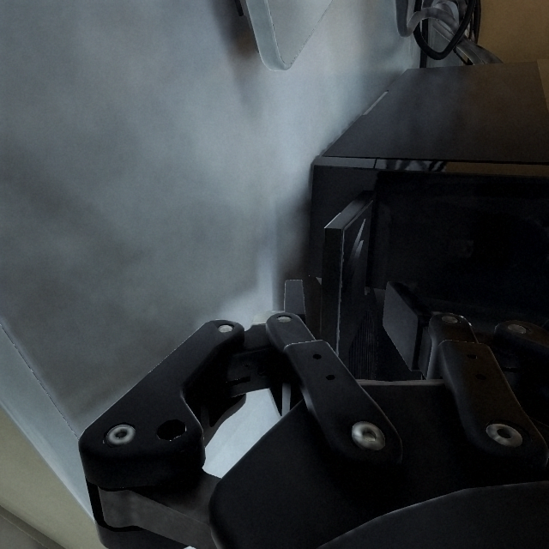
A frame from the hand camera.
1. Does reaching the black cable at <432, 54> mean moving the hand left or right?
right
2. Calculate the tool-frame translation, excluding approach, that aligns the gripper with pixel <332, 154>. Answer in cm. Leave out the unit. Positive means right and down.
0.6, -5.7
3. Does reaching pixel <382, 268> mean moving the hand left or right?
right
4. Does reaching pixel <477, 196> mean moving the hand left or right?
right
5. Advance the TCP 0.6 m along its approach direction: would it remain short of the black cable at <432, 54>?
Nope
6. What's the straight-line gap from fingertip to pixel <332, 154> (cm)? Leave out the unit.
10.6
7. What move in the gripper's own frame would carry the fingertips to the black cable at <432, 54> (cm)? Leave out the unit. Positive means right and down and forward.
14.3, -15.0, 32.3
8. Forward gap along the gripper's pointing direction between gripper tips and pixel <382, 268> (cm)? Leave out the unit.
5.4
